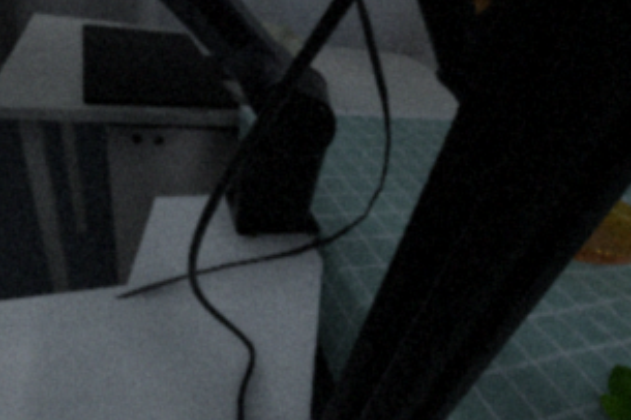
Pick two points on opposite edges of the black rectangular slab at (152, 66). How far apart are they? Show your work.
Actual size ≈ 27.3 cm
Endpoints: (82, 64), (212, 69)
Size in pixels = √((212 − 82)² + (69 − 64)²) = 130 px
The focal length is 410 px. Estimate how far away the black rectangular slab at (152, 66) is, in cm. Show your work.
Depth = focal length × actual size ÷ size in pixels = 410 × 27.3 ÷ 130 = 86.1 cm
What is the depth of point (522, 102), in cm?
9.3
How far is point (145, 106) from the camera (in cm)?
74.8
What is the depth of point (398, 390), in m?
0.130
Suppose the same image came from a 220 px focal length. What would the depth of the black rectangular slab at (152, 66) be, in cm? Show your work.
Depth = focal length × actual size ÷ size in pixels = 220 × 27.3 ÷ 130 = 46.2 cm
